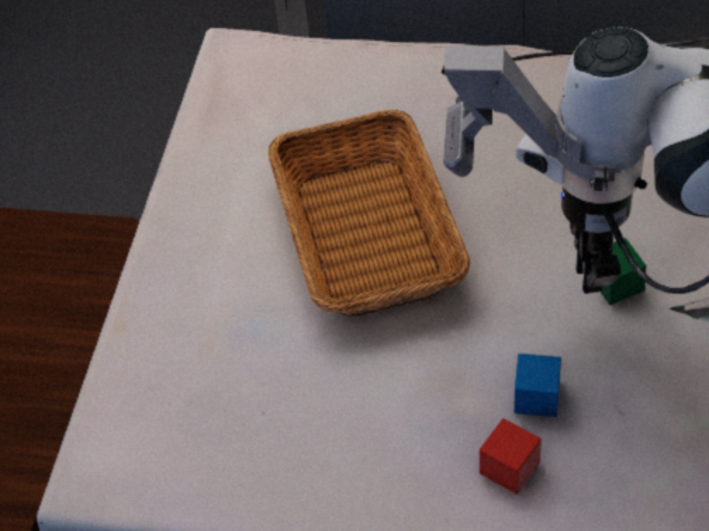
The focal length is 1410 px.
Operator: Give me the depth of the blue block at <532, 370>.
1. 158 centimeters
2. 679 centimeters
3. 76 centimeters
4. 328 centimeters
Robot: 1
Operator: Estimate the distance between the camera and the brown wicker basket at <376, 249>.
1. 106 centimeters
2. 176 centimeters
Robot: 2
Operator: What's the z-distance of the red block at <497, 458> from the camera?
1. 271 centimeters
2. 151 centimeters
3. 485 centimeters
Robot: 2
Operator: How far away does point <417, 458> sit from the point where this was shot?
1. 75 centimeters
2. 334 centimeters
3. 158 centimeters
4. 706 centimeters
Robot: 3
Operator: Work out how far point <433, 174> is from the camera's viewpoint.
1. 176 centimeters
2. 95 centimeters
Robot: 1
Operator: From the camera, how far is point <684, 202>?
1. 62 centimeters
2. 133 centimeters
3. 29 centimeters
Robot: 2
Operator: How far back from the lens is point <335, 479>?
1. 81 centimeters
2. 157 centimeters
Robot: 2
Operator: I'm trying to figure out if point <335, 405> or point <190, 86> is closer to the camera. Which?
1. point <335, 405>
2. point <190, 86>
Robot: 1
